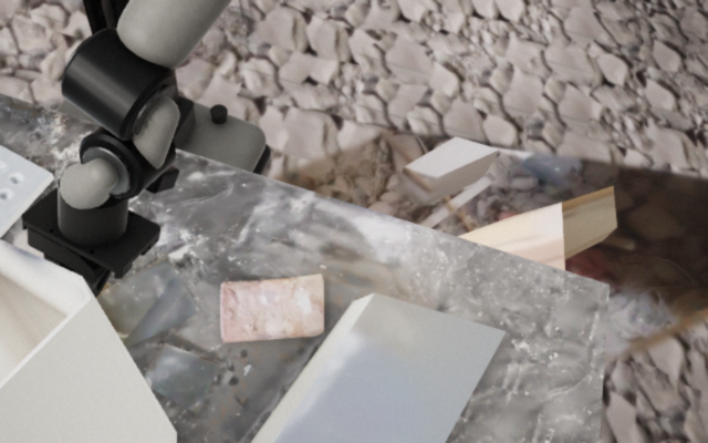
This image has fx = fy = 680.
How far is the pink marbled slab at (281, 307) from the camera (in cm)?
71.3
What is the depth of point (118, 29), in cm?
48.4
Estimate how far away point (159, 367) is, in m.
0.685
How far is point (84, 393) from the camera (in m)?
0.509
